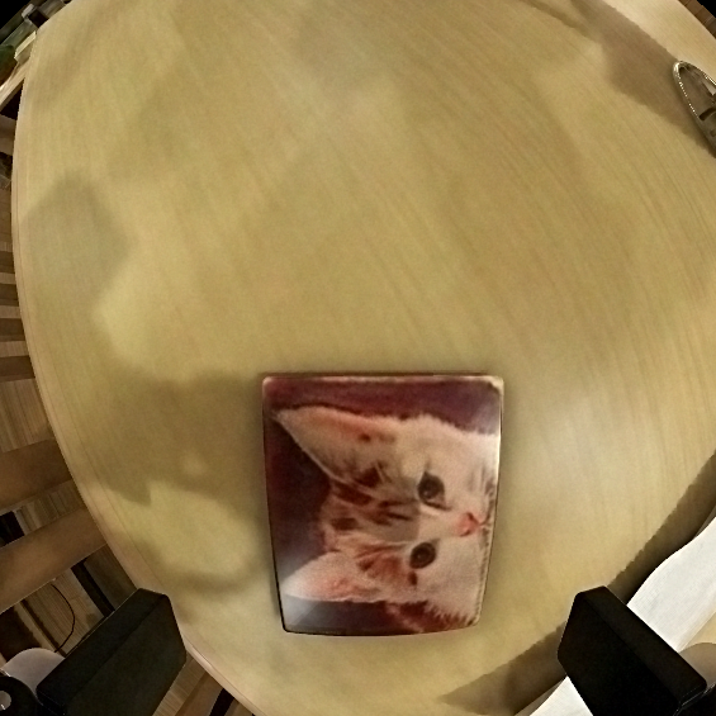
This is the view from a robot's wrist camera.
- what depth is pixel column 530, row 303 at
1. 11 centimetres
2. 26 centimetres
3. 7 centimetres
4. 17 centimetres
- 1.
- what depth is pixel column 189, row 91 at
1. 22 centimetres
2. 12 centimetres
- 2.
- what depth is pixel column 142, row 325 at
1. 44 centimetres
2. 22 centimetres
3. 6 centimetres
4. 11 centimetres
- 4.
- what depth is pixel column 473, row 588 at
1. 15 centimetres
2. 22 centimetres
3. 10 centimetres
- 3.
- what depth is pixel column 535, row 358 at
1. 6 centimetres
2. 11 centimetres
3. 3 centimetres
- 2.
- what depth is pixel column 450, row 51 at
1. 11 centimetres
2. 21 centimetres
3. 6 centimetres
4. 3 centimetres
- 1.
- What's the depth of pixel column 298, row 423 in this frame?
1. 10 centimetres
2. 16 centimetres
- 1.
